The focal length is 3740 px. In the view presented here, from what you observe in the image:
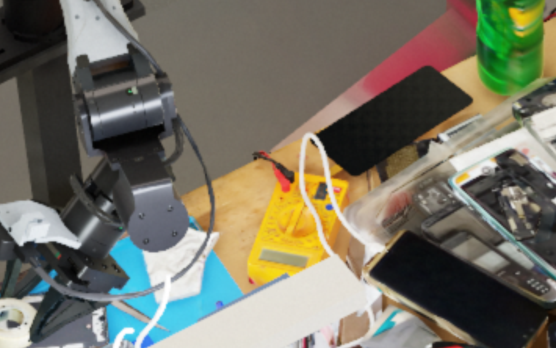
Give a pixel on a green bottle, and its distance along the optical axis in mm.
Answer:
(509,22), 3624 mm

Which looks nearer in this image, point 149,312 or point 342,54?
point 149,312

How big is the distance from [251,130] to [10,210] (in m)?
1.372

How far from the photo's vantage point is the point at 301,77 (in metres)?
4.771

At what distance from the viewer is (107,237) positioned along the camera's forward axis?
3384mm

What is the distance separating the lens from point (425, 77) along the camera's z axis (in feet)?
12.239

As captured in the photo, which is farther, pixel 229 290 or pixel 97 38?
pixel 229 290

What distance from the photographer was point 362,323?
351.0cm

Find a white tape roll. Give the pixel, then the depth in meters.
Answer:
(3, 309), 3.433 meters

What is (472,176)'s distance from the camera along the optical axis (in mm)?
3592

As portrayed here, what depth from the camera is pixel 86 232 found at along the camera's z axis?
3379mm

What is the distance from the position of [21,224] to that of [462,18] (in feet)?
4.770

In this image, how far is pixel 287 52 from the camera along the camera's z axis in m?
4.802

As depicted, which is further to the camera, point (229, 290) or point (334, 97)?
point (334, 97)

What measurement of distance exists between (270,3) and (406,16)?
17.9 centimetres

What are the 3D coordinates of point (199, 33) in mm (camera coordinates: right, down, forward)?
(-101, -181, 4832)

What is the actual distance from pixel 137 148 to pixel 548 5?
1.334 metres

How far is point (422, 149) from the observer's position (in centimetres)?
366.3

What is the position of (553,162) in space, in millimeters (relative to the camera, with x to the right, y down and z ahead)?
(267, -11, 3621)
